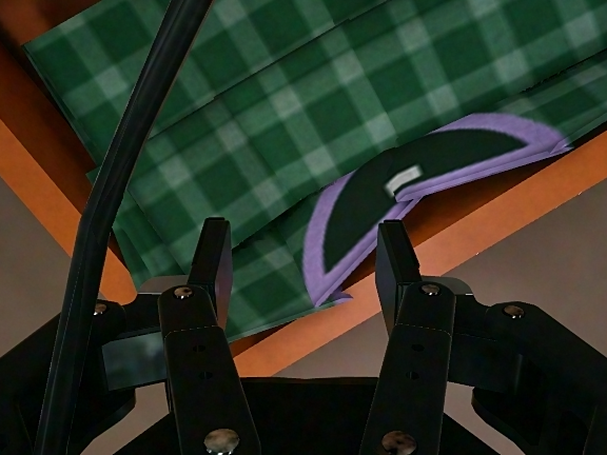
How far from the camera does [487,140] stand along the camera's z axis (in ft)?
1.151

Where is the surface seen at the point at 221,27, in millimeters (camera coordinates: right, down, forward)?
(-46, -113, 371)

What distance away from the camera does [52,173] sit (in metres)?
0.356

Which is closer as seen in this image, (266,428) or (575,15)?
(266,428)

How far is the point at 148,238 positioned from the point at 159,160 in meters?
0.045

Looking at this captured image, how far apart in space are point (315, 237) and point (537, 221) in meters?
0.144

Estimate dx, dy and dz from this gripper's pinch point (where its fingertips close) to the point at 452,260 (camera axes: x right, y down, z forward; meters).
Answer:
(0.080, 0.010, 0.155)

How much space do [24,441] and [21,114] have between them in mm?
295

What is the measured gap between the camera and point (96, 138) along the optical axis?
0.361 meters

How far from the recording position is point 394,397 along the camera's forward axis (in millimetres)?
112

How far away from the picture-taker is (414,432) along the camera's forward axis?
0.105 meters

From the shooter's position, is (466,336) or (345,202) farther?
(345,202)

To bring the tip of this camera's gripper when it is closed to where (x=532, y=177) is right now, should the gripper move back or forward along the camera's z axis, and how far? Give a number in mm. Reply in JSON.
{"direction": "forward", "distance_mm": 138}

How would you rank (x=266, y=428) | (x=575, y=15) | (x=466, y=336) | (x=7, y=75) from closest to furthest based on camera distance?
(x=266, y=428), (x=466, y=336), (x=575, y=15), (x=7, y=75)

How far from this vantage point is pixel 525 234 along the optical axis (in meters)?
0.417

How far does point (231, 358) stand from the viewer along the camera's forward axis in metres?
0.123

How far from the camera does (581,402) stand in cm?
12.4

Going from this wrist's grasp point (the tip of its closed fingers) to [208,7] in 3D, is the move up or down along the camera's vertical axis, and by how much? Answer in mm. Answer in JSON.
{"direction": "up", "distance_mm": 40}

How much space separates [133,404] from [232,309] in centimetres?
20.4

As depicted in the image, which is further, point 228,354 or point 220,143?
point 220,143

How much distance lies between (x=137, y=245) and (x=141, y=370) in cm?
22.7

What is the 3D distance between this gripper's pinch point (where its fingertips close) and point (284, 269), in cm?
18.0

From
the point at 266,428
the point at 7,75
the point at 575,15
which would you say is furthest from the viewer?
the point at 7,75

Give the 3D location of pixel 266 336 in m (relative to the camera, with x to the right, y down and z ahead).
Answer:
(-0.022, 0.063, 0.380)

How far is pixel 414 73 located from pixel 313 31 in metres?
0.061

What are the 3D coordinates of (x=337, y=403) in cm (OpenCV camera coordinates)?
(0.6, 3.3, 12.1)

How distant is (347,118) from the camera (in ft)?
1.248
